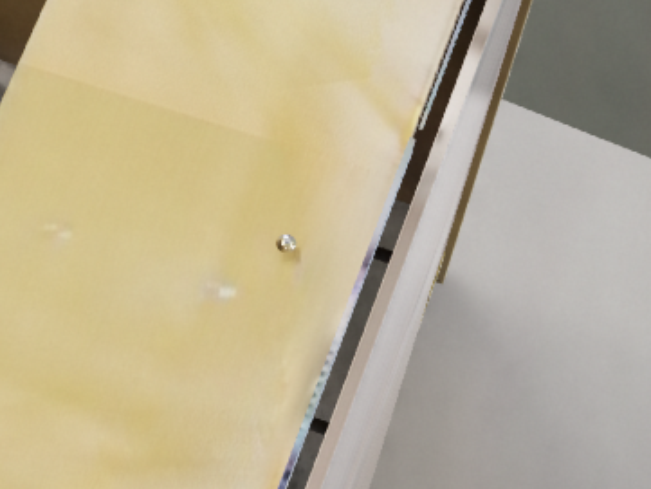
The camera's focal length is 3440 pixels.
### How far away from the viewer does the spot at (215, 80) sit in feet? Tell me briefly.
Close to 4.4 ft.

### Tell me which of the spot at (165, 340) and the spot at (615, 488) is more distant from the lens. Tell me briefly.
The spot at (615, 488), by depth.

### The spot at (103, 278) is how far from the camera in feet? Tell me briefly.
Roughly 4.2 ft from the viewpoint.

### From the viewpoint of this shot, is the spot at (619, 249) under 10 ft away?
yes

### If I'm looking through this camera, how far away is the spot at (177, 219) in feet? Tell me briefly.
Roughly 4.3 ft.

